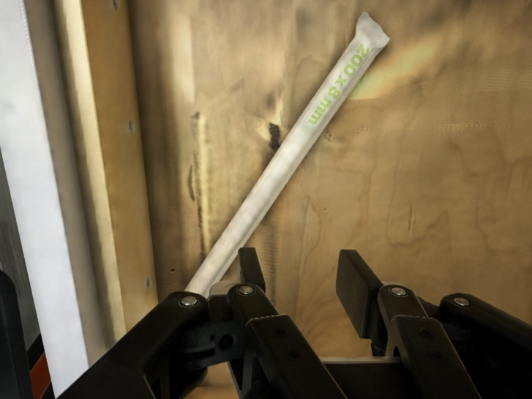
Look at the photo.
Operator: The spot at pixel (39,383) closer than 20 centimetres to the fingertips? True or false?
Robot: false
Operator: The spot at pixel (504,124) closer than 40 centimetres to the fingertips? True or false?
Robot: true
